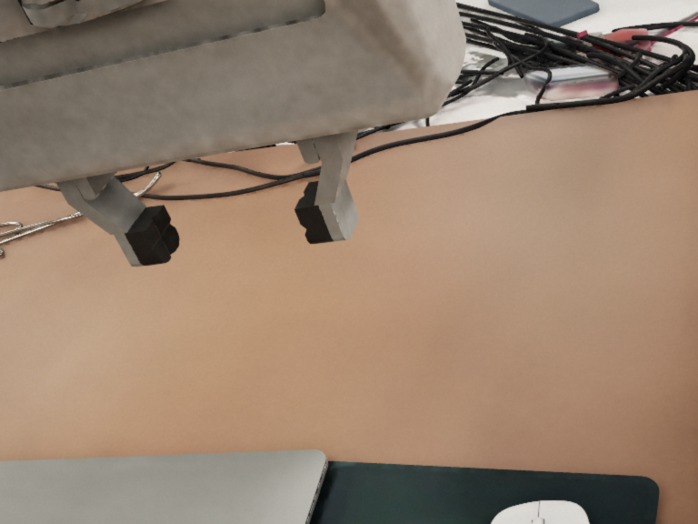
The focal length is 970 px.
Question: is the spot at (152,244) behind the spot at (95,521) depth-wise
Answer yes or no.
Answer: No.

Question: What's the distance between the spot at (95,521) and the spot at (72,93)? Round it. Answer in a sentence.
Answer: The Euclidean distance from the spot at (95,521) to the spot at (72,93) measures 41 cm.

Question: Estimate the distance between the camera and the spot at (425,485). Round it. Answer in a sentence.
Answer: The camera is separated from the spot at (425,485) by 60 cm.

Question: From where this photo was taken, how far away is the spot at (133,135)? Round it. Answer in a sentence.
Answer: Looking through the camera, the spot at (133,135) is about 33 cm away.

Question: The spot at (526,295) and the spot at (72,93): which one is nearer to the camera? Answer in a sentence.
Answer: Between the spot at (526,295) and the spot at (72,93), the one closer to the camera is the spot at (72,93).

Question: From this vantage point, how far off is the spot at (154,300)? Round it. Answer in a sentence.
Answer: Along the camera's viewing axis, the spot at (154,300) is 89 cm out.

